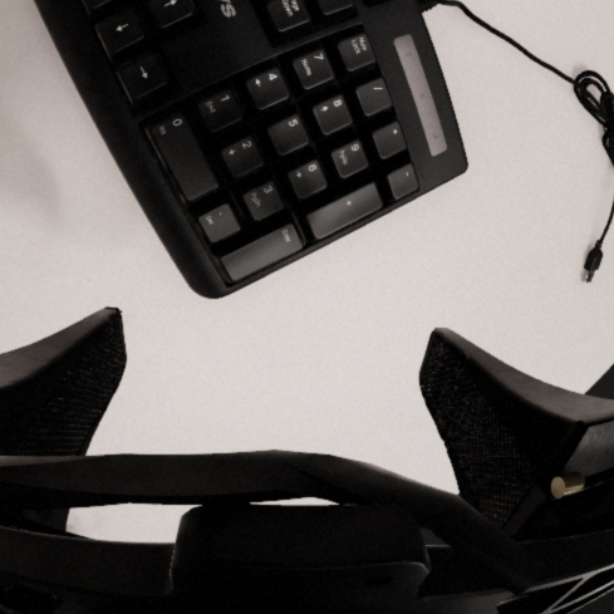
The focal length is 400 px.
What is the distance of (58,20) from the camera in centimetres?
9.5

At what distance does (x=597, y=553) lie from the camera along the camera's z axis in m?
0.04

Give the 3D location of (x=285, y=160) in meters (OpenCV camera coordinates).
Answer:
(-0.008, -0.057, 0.147)

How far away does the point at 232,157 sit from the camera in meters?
0.13

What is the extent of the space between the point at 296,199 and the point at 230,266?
38 mm

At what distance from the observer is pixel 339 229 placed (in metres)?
0.16

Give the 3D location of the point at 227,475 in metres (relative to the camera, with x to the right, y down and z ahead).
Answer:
(-0.006, 0.014, 0.030)

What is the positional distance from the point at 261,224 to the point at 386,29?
0.315 feet

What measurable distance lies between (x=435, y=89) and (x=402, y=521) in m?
0.17

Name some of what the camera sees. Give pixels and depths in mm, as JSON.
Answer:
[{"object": "keyboard usb cable", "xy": [594, 261], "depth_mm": 269}]

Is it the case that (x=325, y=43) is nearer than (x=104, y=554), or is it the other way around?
(x=104, y=554)

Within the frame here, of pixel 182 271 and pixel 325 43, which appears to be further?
pixel 182 271

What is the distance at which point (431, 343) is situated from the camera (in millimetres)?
126

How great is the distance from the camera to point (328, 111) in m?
0.14

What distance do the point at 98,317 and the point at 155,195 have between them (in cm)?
5.7

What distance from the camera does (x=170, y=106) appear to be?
12.6cm

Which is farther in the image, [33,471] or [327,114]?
[327,114]

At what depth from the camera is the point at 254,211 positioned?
147 millimetres
